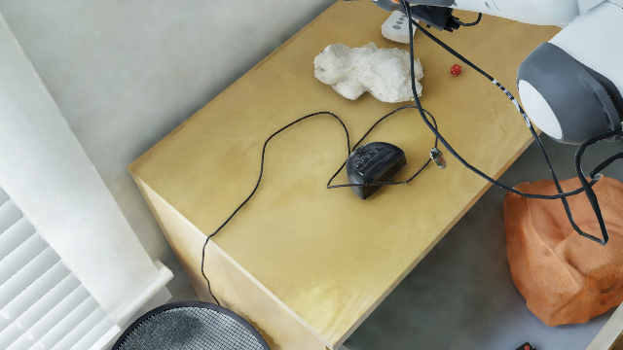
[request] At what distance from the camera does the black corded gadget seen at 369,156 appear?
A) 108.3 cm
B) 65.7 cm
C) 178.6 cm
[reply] A
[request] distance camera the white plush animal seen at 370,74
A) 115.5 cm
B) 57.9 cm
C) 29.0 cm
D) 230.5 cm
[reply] A
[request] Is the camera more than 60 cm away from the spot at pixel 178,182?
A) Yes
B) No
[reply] A
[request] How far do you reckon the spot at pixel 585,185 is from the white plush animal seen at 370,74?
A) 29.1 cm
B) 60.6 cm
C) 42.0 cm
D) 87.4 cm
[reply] B
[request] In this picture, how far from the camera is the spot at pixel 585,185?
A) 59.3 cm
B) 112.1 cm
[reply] A
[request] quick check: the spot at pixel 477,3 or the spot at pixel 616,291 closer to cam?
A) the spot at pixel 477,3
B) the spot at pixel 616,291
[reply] A
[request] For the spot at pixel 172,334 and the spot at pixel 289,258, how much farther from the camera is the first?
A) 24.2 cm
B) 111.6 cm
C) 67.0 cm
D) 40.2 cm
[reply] A
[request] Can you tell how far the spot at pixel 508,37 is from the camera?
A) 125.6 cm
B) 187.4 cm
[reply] A
